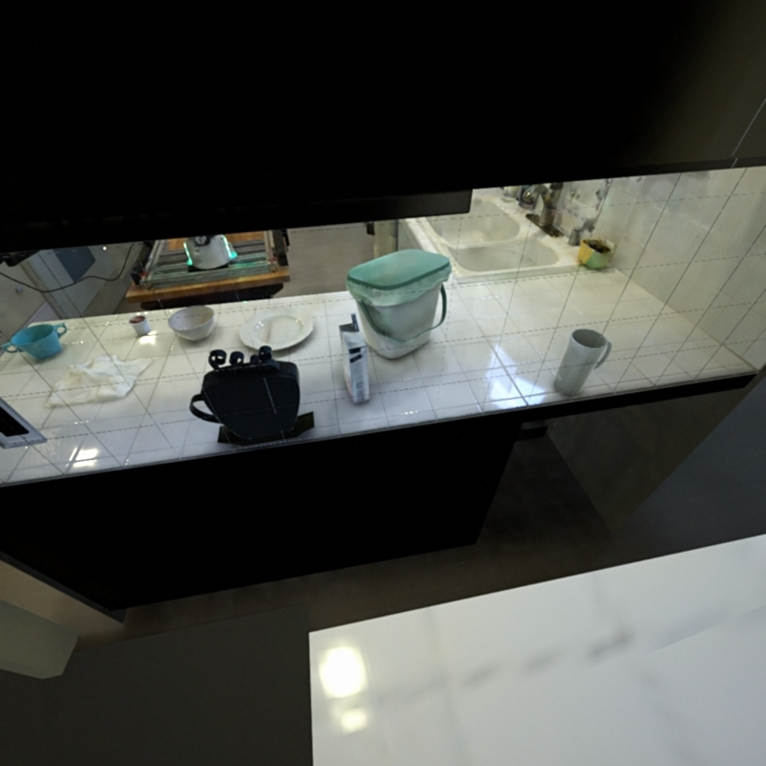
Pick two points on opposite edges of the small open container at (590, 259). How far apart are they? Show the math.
True size: about 11.7 cm
Edge pixels: (580, 245), (606, 262)
Apparent size = sqrt((606 - 580)^2 + (262 - 245)^2) = 31 px
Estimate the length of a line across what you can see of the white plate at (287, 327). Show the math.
True size: about 21.2 cm
Edge pixels: (240, 328), (312, 328)
Apparent size = 312 - 240 = 72 px
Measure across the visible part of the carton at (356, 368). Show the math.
True size: about 18.8 cm
Edge pixels: (351, 323), (360, 402)
Apparent size = sqrt((360 - 351)^2 + (402 - 323)^2) = 80 px
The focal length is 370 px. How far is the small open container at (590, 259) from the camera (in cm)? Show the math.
Distance = focal length * true size / apparent size = 370 * 11.7 / 31 = 139.6 cm
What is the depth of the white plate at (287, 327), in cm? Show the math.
Distance = focal length * true size / apparent size = 370 * 21.2 / 72 = 108.9 cm
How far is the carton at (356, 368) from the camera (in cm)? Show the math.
Distance = focal length * true size / apparent size = 370 * 18.8 / 80 = 87.0 cm
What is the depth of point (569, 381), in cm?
85.6
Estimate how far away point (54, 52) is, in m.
0.345
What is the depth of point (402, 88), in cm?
41.0
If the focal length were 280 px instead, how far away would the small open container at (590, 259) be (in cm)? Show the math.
Distance = focal length * true size / apparent size = 280 * 11.7 / 31 = 105.7 cm
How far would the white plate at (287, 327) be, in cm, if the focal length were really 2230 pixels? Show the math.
Distance = focal length * true size / apparent size = 2230 * 21.2 / 72 = 656.6 cm
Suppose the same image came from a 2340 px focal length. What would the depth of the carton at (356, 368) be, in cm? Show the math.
Distance = focal length * true size / apparent size = 2340 * 18.8 / 80 = 549.9 cm
